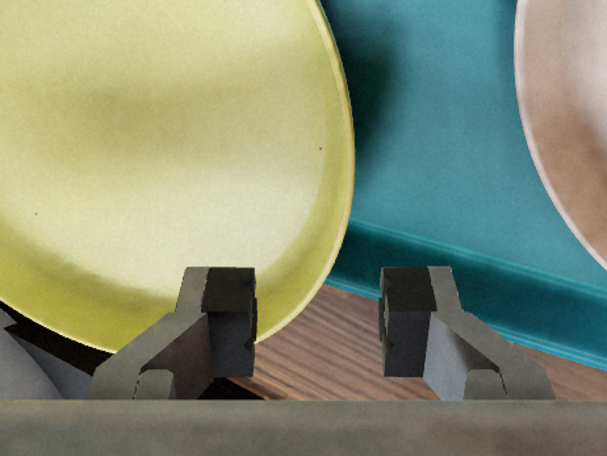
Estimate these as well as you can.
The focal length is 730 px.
- Looking at this photo, what's the depth of point column 511, row 266? Give it in cm.
- 23.1 cm
- Estimate the distance between the camera and point column 489, row 62. Give it in cm.
- 19.1 cm
- Need depth of point column 474, row 359 from the camera. Give it in cm.
- 13.2 cm
- Measured from the camera, is point column 313, row 337 farther than point column 245, row 193?
- Yes
- Report the depth value at point column 597, row 323. Give it in cm.
- 22.3 cm
- What's the as-the-crow-flies distance from point column 3, row 68 to point column 597, row 323? Give it in cm.
- 20.7 cm
- Check whether the distance from the camera to point column 3, row 68 is below 10 cm.
- No
